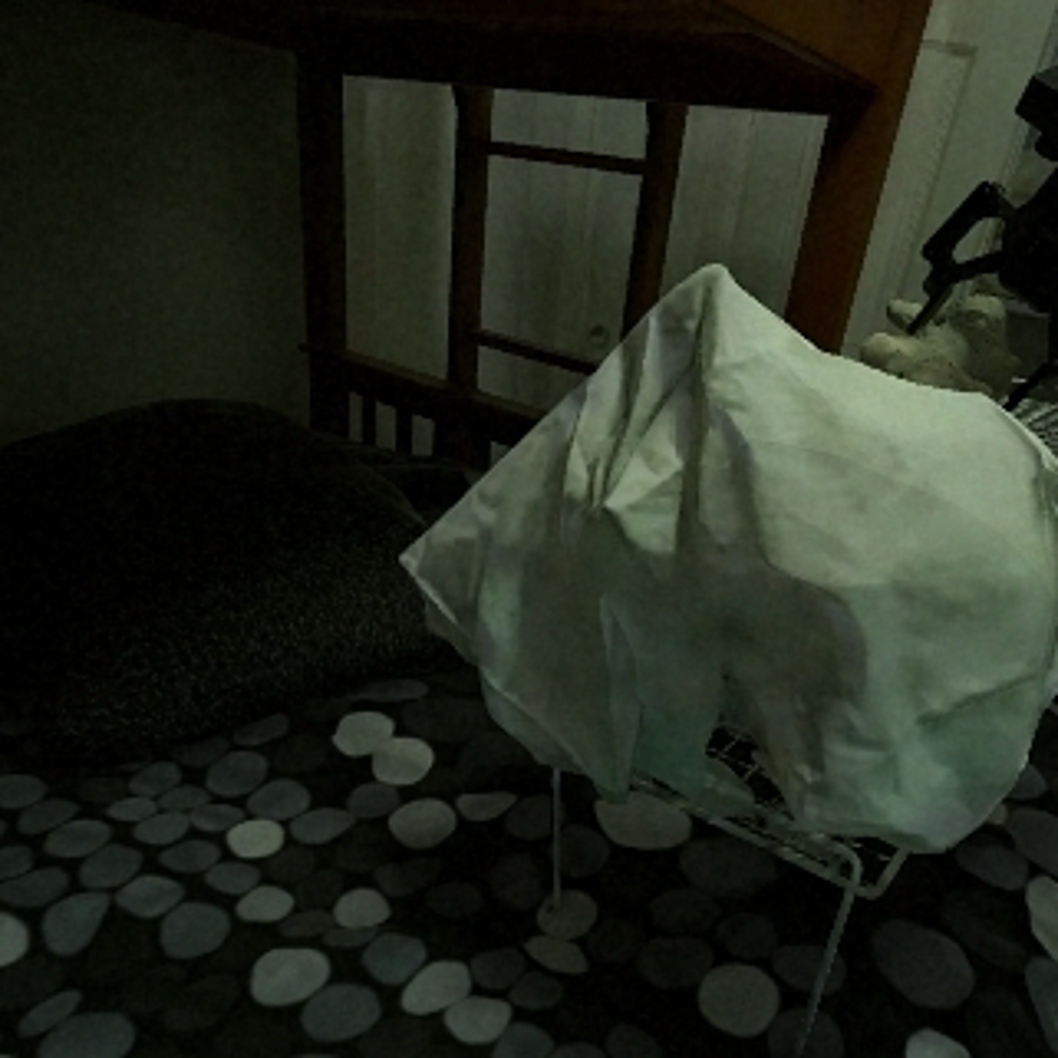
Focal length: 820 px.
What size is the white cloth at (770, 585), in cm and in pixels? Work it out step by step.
Real size ≈ 32.6 cm
Edge pixels: (507, 454), (1037, 719)
Apparent size = sqrt((1037 - 507)^2 + (719 - 454)^2) = 593 px
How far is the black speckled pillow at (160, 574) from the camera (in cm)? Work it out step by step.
Real size ≈ 42.5 cm
Edge pixels: (3, 625), (404, 497)
Apparent size = sqrt((404 - 3)^2 + (625 - 497)^2) = 421 px
Distance = focal length * real size / apparent size = 820 * 42.5 / 421 = 82.8 cm
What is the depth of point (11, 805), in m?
0.65
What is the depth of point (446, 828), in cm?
71.8
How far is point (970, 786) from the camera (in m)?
0.37
